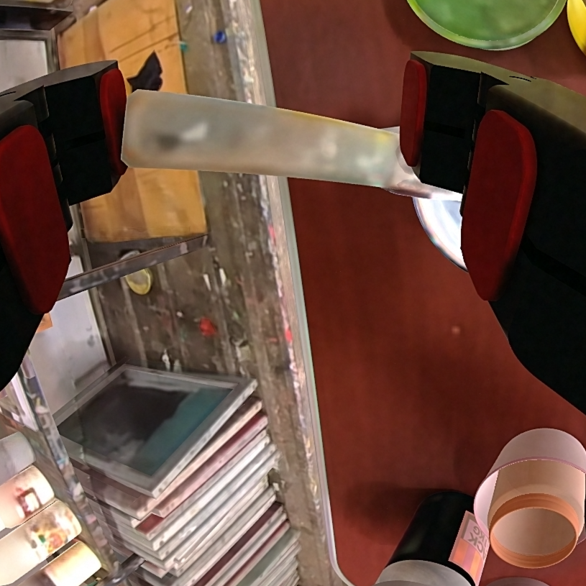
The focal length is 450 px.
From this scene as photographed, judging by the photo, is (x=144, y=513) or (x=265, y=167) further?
(x=144, y=513)

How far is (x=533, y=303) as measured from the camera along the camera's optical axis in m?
0.07

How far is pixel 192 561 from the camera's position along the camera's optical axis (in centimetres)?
111.8

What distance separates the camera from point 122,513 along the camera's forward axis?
997 millimetres

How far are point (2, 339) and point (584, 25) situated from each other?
32.7cm

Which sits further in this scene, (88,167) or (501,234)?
(88,167)

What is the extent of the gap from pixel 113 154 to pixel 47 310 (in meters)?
0.07

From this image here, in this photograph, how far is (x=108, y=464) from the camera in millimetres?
1075

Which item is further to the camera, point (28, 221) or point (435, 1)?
point (435, 1)

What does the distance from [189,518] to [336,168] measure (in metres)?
1.12

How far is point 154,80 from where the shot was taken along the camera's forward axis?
3.825ft

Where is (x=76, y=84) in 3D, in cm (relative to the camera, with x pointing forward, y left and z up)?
(10.8, 6.1, 5.9)

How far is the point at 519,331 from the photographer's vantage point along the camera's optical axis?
0.07 metres

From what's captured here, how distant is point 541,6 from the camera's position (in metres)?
0.22

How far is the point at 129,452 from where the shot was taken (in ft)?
3.77

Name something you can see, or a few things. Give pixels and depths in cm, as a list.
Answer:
- stirring stick [308, 146]: 16.7 cm

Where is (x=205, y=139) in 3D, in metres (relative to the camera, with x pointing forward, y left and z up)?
(0.144, 0.029, 0.052)

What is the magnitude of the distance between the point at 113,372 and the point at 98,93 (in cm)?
161.2
